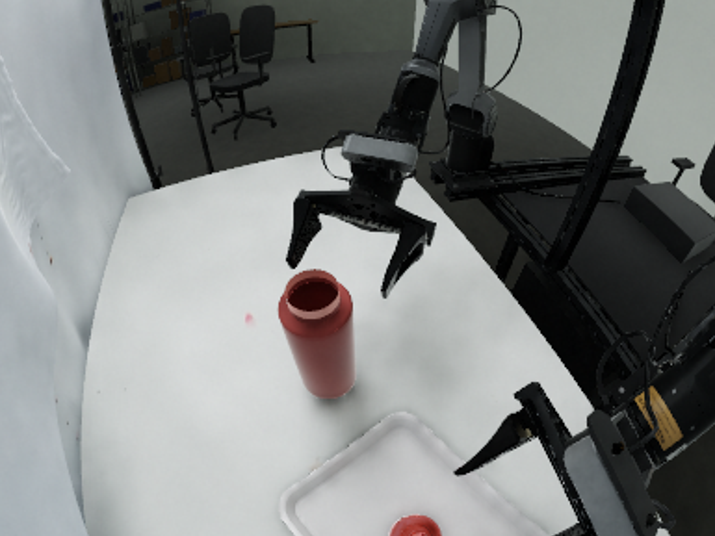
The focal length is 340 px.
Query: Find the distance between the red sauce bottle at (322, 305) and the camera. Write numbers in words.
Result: Thirty-six centimetres
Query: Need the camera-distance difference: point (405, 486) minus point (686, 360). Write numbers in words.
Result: Seventeen centimetres
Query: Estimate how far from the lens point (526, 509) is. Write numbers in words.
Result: Twenty-seven centimetres
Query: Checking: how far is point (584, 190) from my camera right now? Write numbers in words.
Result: Forty-three centimetres
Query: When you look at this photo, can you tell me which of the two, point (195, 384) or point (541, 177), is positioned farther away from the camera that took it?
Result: Point (541, 177)
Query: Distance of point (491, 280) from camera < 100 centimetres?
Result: Yes
